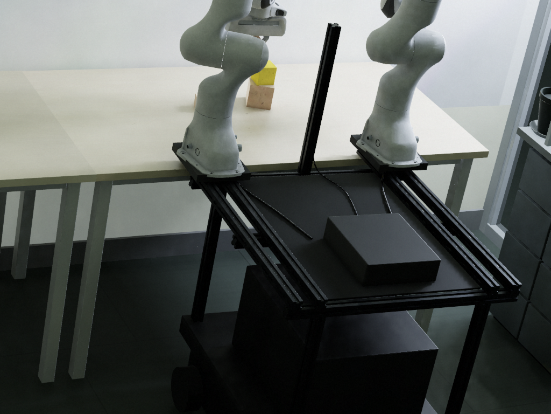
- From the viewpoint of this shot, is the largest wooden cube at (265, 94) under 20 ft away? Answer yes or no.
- yes
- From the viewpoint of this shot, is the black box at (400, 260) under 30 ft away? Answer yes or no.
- yes
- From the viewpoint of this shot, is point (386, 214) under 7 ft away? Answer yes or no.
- no
